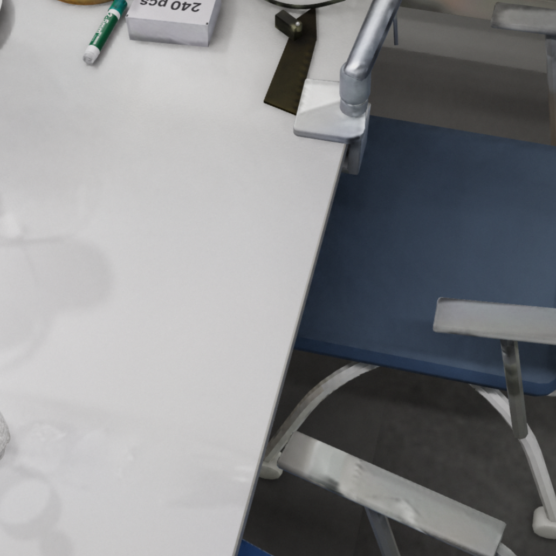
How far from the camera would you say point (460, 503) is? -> About 1.26 m.
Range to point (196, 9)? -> About 1.54 m.
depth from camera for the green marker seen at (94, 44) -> About 1.54 m.
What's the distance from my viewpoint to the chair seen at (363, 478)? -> About 1.28 m.
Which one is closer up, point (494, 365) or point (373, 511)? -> Point (373, 511).
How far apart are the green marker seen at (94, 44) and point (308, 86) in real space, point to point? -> About 0.30 m.
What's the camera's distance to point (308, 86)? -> About 1.51 m.
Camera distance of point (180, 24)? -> About 1.53 m.
